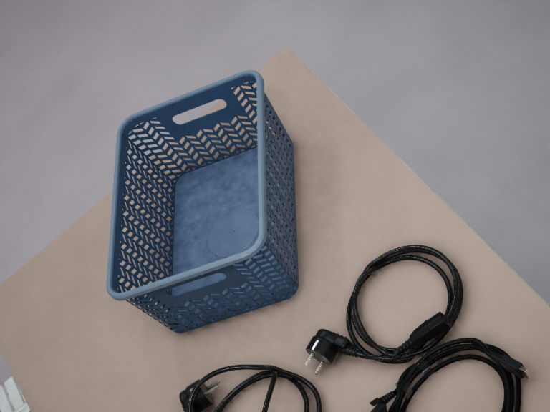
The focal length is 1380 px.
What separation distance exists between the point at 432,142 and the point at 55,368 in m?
1.374

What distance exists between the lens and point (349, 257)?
1736mm

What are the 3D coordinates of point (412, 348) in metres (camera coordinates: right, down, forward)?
(0.160, 0.166, 1.606)

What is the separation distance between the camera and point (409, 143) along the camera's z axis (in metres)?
3.068

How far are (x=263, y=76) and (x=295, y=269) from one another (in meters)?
0.376

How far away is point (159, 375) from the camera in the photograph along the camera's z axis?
1.777m

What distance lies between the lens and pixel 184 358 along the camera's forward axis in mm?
1773

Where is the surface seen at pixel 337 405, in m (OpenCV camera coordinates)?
(0.073, 0.233, 1.616)

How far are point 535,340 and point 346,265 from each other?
28.9cm

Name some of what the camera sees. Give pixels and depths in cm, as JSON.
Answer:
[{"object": "black coiled cable", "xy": [439, 323], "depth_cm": 156.0}, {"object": "blue plastic basket", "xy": [213, 254], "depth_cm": 184.9}]

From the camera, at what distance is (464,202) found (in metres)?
2.897

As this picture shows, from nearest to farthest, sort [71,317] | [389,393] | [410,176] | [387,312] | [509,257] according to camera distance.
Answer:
[389,393]
[387,312]
[410,176]
[71,317]
[509,257]

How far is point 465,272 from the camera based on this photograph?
5.367ft

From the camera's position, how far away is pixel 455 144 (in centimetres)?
300.0

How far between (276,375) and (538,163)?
1.358 meters

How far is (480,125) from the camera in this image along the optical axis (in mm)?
2997

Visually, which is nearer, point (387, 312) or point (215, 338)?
point (387, 312)
